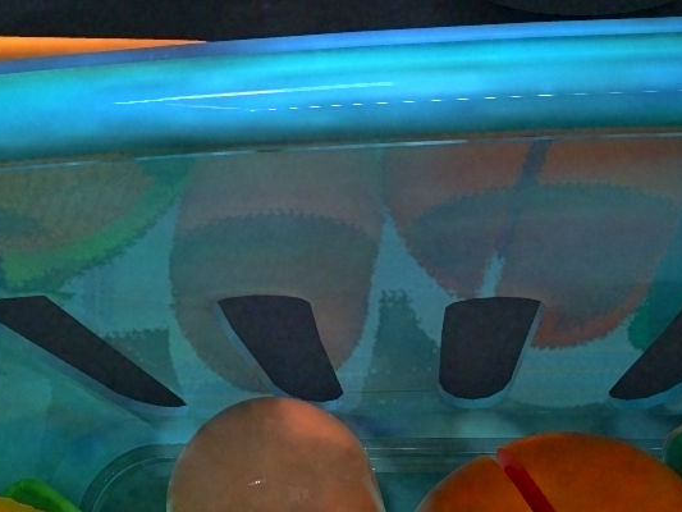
<question>I want to know how far the spot at 457,53 is from the camera. Give it in millimeters. Just the number.</question>
<answer>76</answer>
<question>The spot at 678,215 or the spot at 494,508: which one is farther away from the camera?</question>
<answer>spot at 494,508</answer>
<question>Along the camera's optical axis, how much farther is the spot at 642,4 than the spot at 191,196? Give it in millimeters. Just the number.</question>
<answer>116</answer>
<question>I'd like the distance from the camera to the spot at 251,164. Give it in millimeters. Just the number.</question>
<answer>82</answer>
<question>Camera-to-spot at 243,274 range? Give it in millimeters. Just the number.</question>
<answer>116</answer>
